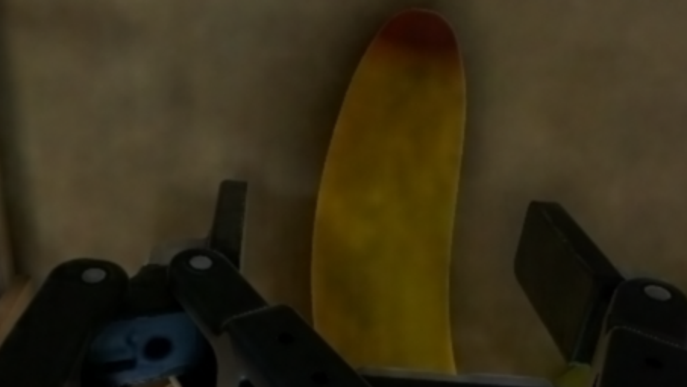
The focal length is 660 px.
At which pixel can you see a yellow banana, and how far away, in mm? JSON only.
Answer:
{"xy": [410, 220], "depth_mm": 153}

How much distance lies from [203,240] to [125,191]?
56 millimetres

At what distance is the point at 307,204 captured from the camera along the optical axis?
0.187m

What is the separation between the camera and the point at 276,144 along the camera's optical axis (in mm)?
178

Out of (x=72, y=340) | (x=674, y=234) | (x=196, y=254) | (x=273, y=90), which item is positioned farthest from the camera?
(x=674, y=234)

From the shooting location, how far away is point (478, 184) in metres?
0.189

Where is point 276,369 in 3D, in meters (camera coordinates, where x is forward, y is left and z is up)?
(0.089, 0.009, -0.024)

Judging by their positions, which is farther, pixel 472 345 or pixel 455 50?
pixel 472 345

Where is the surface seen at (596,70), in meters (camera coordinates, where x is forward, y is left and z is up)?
(0.178, -0.063, 0.031)

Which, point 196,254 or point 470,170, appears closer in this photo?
point 196,254

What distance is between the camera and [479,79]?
176mm

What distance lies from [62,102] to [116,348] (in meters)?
0.083

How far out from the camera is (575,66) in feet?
0.580

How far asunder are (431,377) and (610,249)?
117 millimetres

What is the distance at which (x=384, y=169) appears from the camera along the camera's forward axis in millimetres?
150

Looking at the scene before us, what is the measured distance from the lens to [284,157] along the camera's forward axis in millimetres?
180

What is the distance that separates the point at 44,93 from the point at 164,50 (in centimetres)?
3.5

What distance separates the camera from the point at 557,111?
7.15 inches
